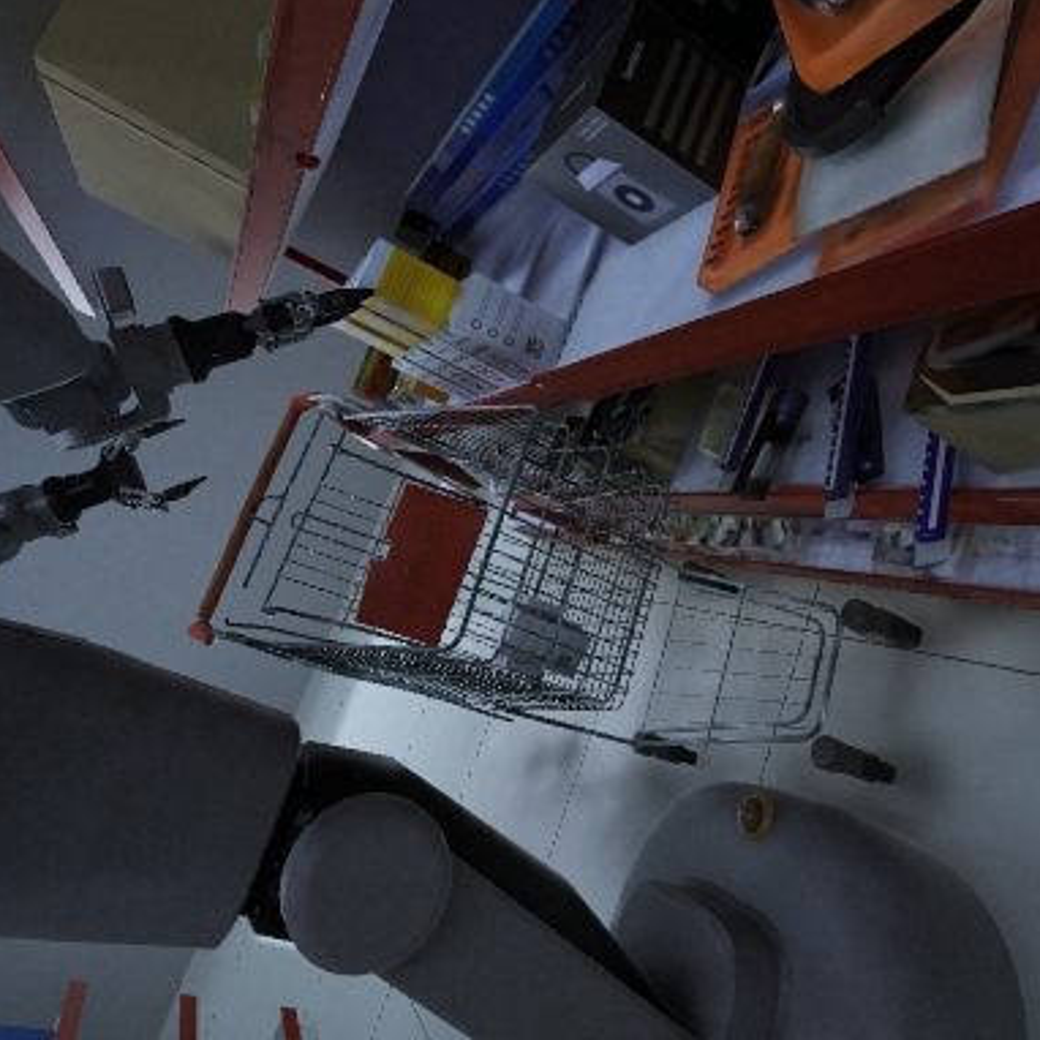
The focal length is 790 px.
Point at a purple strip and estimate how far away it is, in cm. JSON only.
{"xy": [845, 491], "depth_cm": 82.5}
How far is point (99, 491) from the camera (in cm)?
108.1
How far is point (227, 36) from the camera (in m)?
0.926
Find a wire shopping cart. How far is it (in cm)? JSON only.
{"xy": [417, 589], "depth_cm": 134.8}
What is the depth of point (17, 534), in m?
1.052
